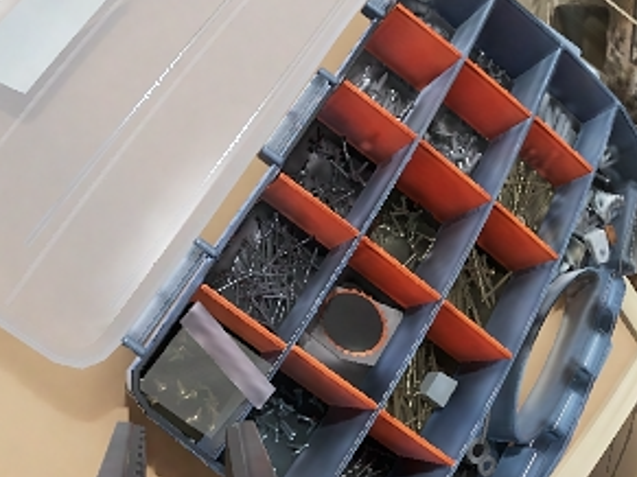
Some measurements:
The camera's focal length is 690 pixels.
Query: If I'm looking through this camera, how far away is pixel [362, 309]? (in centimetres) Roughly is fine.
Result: 33 cm
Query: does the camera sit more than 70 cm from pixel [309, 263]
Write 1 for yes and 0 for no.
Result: 0
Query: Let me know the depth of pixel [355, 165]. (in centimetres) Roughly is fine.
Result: 36 cm
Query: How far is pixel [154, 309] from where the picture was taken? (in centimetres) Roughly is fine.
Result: 26 cm
